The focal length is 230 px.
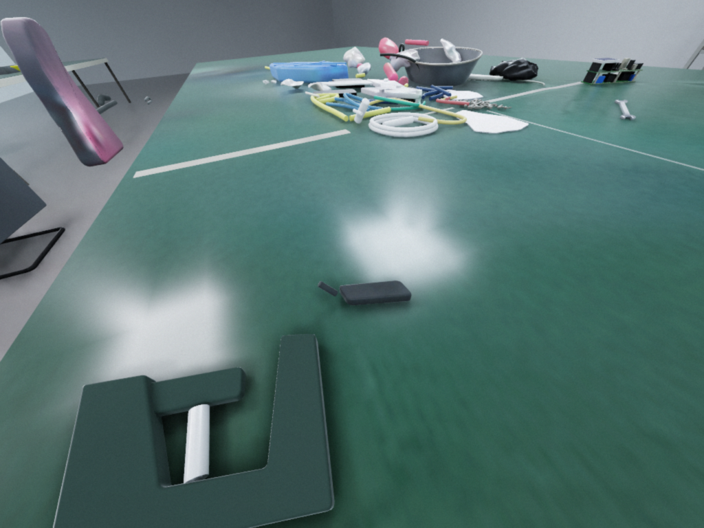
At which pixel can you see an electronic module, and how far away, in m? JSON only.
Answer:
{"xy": [612, 78], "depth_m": 0.510}

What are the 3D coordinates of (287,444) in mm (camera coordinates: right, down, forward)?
(-25, 70, 91)

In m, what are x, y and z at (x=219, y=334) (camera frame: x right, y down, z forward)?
(-0.078, 0.041, 0.138)

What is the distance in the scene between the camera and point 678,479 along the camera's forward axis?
0.085 metres

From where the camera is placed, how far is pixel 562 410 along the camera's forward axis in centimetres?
10.2

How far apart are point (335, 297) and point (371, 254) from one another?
47 millimetres

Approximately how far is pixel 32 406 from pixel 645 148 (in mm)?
570

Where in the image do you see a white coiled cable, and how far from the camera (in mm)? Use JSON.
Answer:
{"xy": [409, 119], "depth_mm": 375}

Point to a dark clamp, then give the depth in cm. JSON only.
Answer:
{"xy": [108, 469], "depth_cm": 8.8}

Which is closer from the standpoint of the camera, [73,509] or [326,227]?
[73,509]

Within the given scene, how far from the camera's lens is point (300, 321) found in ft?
0.462

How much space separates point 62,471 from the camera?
0.319ft

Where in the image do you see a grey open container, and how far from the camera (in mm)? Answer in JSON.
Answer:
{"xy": [441, 60], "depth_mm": 681}

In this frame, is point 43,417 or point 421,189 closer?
point 43,417

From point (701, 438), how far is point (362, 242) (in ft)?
0.602

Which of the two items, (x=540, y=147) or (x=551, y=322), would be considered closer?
(x=551, y=322)

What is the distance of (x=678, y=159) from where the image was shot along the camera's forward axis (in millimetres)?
254

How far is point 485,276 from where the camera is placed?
0.157 meters

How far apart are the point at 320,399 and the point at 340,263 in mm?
93

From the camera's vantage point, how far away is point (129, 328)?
5.67 inches

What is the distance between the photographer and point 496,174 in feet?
0.835
